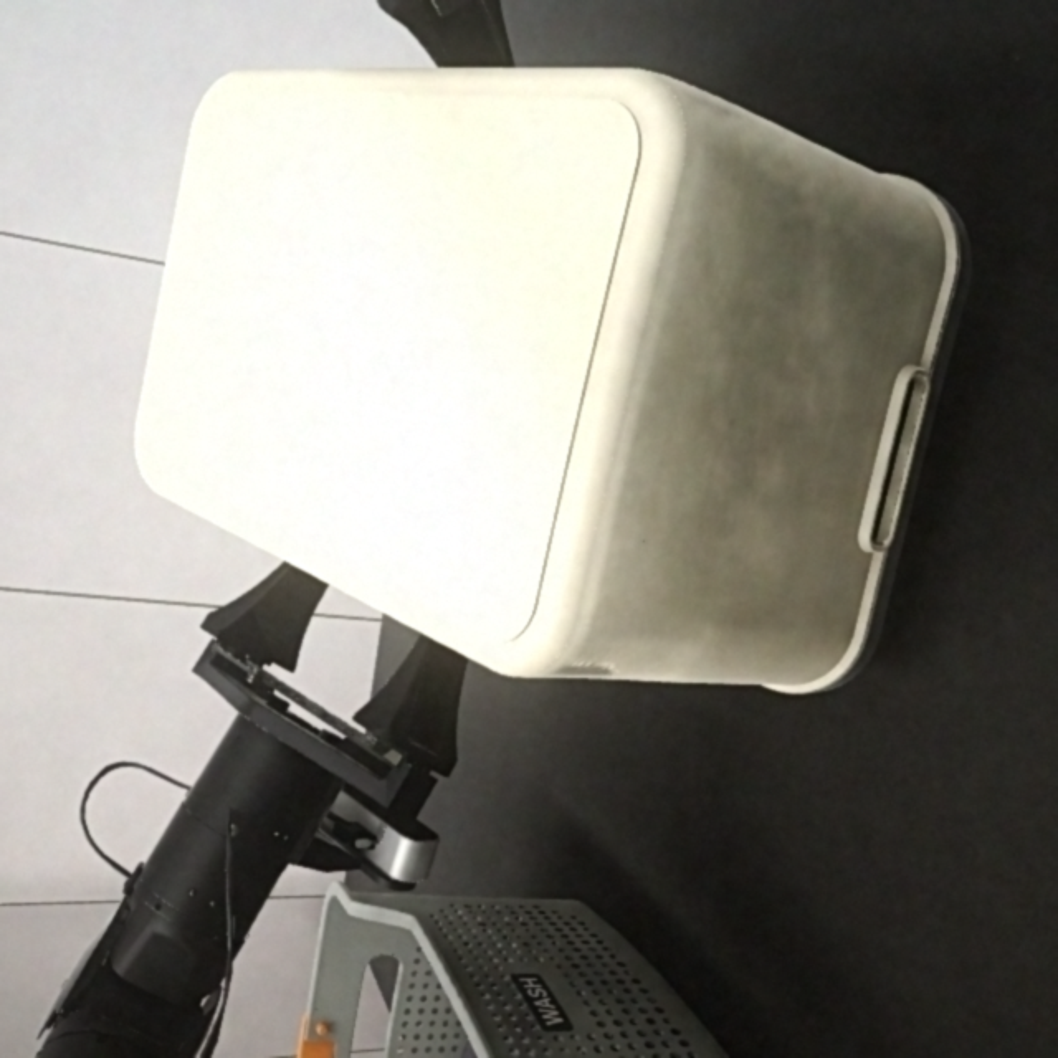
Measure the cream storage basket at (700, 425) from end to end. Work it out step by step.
Actual size ~ 36.8 cm
Opposite edges: (165, 268), (923, 461)
Size in pixels = sqrt((923 - 165)**2 + (461 - 268)**2) = 782 px
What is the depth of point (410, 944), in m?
0.813
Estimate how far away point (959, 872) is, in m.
0.503
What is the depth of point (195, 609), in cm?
137.4
